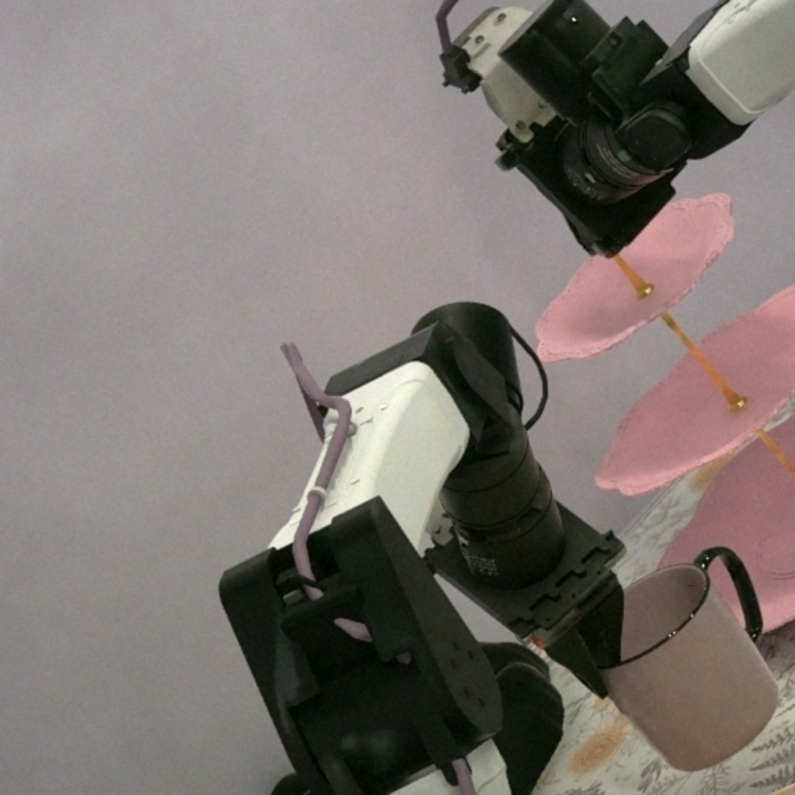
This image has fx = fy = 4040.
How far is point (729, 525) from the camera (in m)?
2.682
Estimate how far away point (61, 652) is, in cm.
262.7
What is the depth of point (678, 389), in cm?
264.9
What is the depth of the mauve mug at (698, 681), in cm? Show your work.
True size ≈ 12.1 cm
Opposite edges: (650, 572), (732, 756)
Apparent size = √((732 − 650)² + (756 − 572)²) = 201 px
Depth = focal length × true size ÷ apparent size = 4040 × 12.1 ÷ 201 = 243.2 cm
